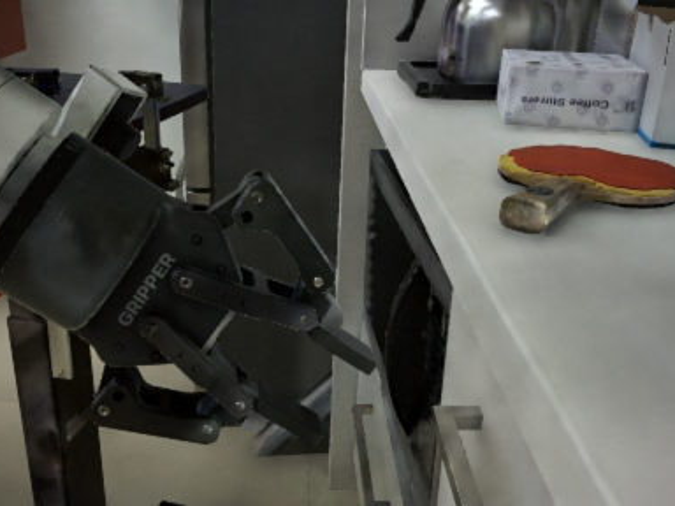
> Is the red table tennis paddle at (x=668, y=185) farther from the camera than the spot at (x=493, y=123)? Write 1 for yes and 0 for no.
0
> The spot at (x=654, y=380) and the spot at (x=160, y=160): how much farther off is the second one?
48.5 centimeters
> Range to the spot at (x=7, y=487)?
148.7 centimeters
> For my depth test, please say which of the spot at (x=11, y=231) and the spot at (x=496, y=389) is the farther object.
The spot at (x=496, y=389)
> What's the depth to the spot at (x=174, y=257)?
31.7 centimeters
